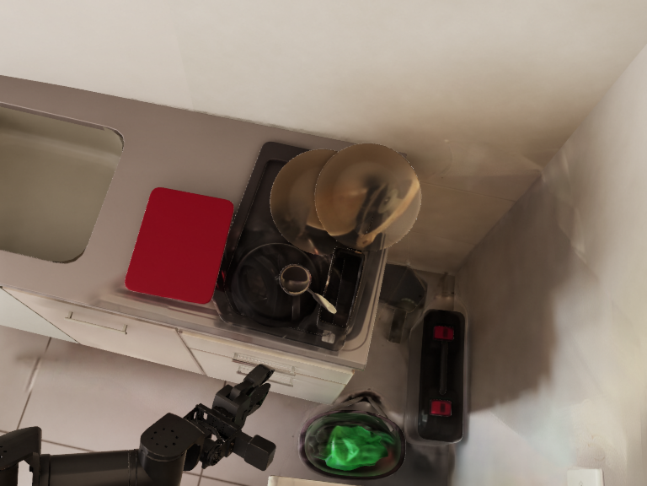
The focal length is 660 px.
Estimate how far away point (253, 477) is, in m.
2.03
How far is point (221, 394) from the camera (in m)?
1.25
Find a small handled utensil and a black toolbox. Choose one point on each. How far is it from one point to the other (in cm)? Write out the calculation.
Small handled utensil: pixel (300, 275), depth: about 131.3 cm
Black toolbox: pixel (435, 348), depth: about 194.8 cm
Offset in the image plane: about 45.0 cm
Depth offset = 194.8 - 131.3 = 63.5 cm
Distance = sqrt(offset in the image plane^2 + depth offset^2) = sqrt(45.0^2 + 63.5^2) = 77.8 cm
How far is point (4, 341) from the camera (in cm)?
212.4
